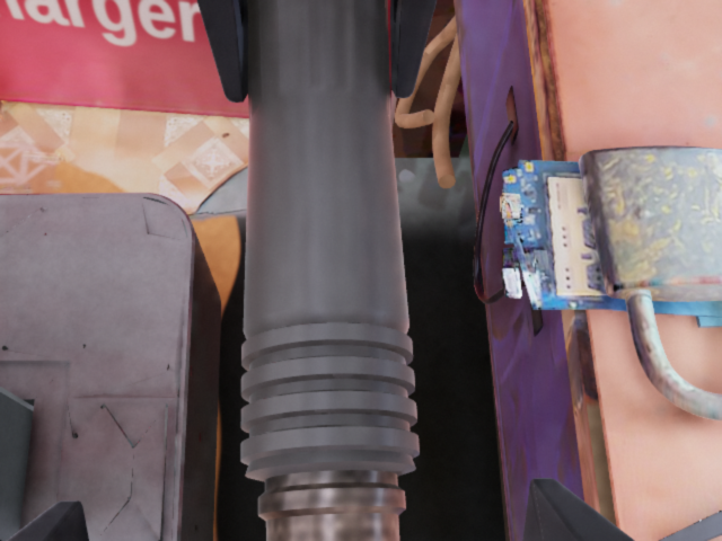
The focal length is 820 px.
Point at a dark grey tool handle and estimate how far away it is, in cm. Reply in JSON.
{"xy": [318, 182], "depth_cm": 15.3}
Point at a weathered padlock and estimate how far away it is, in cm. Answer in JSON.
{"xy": [634, 239], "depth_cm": 22.2}
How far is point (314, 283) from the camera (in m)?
0.146
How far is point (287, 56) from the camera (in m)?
0.165
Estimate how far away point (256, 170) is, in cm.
16.1
